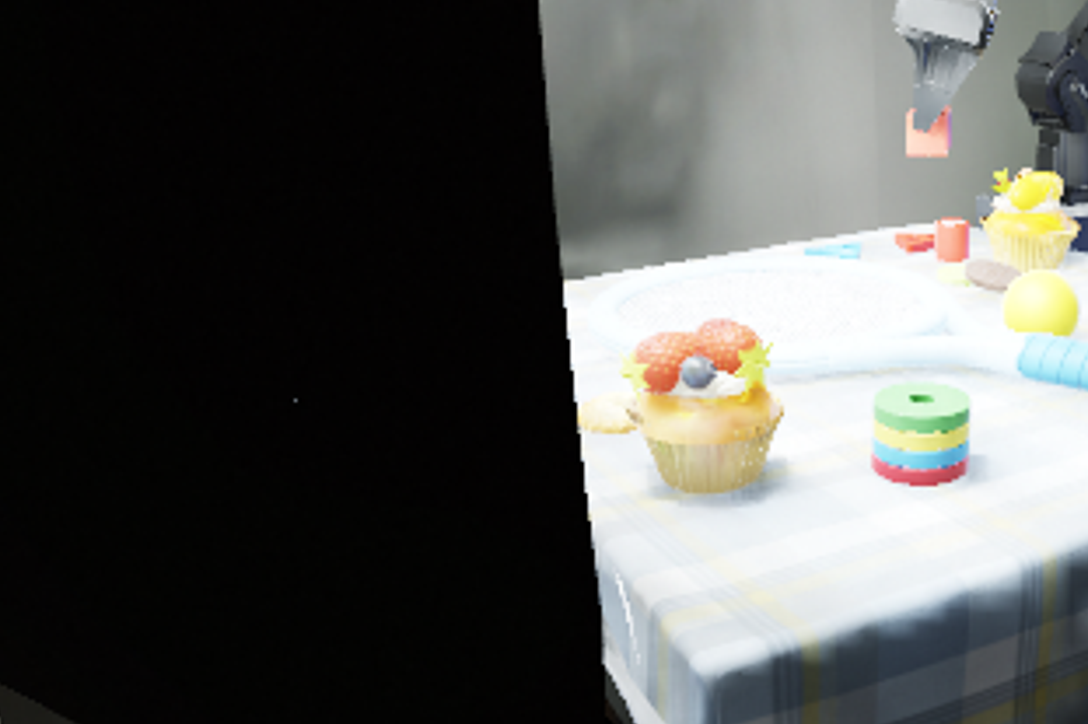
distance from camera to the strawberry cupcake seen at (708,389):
0.452 metres.
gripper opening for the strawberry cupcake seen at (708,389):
0.063 metres.
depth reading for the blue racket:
0.723 metres.
